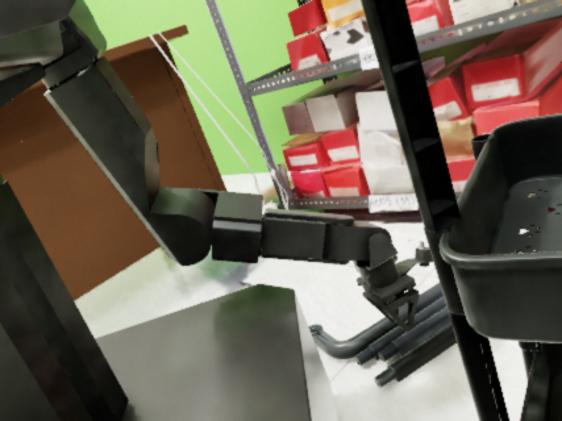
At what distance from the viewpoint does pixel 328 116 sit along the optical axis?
158.4cm

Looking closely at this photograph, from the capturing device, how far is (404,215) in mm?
1572

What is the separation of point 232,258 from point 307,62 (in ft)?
2.818

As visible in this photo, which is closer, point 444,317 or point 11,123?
point 444,317

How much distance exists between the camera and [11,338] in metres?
0.532

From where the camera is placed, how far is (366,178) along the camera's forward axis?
1.563 m

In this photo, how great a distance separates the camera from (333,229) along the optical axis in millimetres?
835

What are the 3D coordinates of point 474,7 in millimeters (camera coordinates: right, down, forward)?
(426, -448, 1135)

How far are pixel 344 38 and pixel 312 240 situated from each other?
0.741 m

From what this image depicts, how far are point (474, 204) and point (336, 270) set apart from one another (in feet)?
2.874

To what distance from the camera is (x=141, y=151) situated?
2.433 feet

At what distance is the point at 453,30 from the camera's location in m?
1.156

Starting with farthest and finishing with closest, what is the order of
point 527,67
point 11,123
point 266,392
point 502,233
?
point 11,123, point 527,67, point 266,392, point 502,233

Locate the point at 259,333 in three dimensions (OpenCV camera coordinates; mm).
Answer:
(-32, 187, 779)

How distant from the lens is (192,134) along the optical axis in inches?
70.37

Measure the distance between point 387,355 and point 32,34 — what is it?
789mm

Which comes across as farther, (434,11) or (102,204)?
(102,204)

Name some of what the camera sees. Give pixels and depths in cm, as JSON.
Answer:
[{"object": "black support pole", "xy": [392, 372], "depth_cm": 92.2}, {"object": "metal shelving rack", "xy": [249, 88], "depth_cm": 173.7}, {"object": "red box", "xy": [537, 48], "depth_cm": 119.0}]
